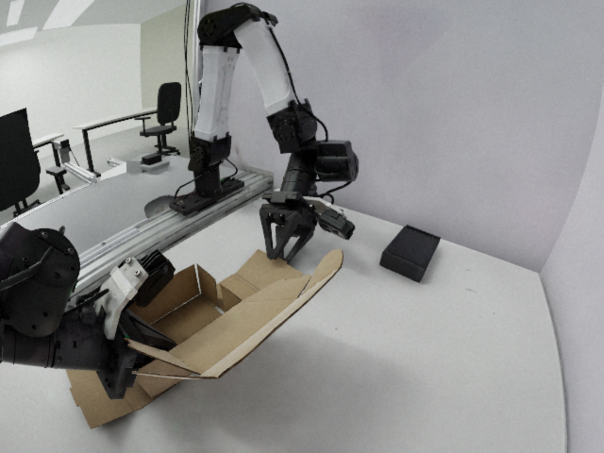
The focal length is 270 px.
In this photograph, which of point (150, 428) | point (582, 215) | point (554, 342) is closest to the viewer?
point (150, 428)

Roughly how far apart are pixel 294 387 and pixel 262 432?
64mm

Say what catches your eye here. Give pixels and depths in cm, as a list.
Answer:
- black rectangular box [400,251]: 44.8 cm

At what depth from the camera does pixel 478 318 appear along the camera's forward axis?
0.343 metres

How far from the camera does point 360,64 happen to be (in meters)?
0.491

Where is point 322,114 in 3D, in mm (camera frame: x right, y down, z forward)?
(47, -261, 590)

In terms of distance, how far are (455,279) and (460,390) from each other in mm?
225

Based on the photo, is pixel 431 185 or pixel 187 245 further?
pixel 431 185

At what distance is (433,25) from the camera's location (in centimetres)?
37.7

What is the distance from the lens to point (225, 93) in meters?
0.474

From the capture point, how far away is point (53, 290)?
0.360ft

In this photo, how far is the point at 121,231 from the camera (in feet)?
1.538

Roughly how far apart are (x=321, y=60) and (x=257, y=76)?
0.207 metres

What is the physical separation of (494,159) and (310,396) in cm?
52.9

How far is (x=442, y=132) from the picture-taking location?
1.546 ft

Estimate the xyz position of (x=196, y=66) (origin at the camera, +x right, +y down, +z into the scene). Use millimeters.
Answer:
(-336, -511, 710)

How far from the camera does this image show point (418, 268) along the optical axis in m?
0.407

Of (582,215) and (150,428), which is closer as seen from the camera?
(150,428)
